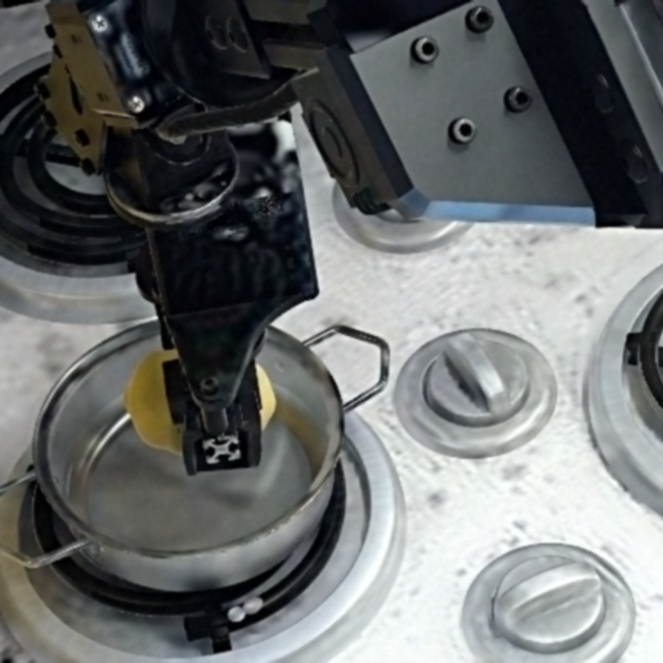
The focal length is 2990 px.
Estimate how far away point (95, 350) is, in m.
0.967
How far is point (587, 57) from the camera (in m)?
0.538
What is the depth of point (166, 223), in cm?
84.8
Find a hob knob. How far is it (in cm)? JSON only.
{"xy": [484, 376], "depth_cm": 98.6}
